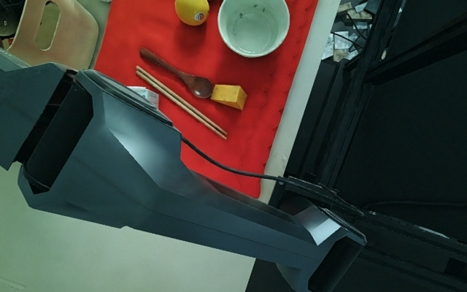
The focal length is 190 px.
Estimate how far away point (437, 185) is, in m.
0.399
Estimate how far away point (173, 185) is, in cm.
12.4
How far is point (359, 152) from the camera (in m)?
0.406
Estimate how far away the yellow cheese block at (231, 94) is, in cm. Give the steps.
True size ≈ 6.9 cm
Endpoints: (213, 88), (245, 99)
Apparent size = √((245 − 213)² + (99 − 88)²) = 34 px
Depth = focal length × true size ÷ apparent size = 190 × 6.9 ÷ 34 = 38.6 cm
